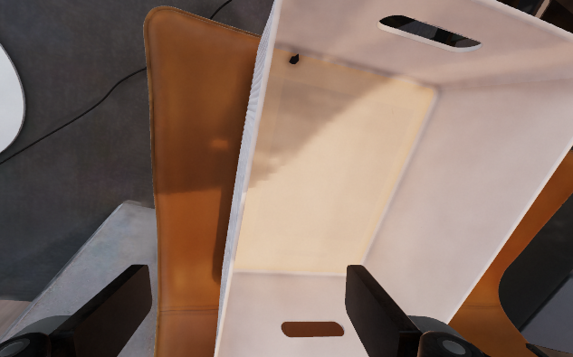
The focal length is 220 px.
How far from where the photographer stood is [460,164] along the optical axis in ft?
1.032

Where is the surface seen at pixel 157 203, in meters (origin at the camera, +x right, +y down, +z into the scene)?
(-0.192, 0.037, 0.293)

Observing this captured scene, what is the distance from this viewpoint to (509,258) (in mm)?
619

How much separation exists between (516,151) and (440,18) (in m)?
0.174

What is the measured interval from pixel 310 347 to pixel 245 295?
11.6 centimetres

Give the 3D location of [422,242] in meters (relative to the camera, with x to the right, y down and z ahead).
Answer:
(0.192, 0.096, 0.342)

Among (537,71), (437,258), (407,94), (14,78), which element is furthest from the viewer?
(14,78)

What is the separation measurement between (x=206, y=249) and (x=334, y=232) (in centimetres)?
22.6

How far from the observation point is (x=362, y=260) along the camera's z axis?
17.25 inches

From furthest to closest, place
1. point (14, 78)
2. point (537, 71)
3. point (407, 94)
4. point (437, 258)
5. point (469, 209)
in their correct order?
1. point (14, 78)
2. point (407, 94)
3. point (437, 258)
4. point (469, 209)
5. point (537, 71)

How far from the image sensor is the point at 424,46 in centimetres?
23.8

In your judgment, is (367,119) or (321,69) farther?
(367,119)

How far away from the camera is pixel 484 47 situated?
0.225 metres

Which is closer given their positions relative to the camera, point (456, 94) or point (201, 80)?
point (201, 80)

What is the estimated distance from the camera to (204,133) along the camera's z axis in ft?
0.919

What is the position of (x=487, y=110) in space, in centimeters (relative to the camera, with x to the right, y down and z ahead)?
(23.3, -7.9, 29.8)

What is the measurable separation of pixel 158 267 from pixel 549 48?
49.5 cm

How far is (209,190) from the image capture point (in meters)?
0.313

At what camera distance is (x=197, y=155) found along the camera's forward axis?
287 millimetres

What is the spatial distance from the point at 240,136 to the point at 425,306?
1.156 feet

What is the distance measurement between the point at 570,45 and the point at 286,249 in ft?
1.202

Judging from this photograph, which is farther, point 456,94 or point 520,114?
point 456,94

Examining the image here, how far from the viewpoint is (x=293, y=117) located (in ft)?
1.031
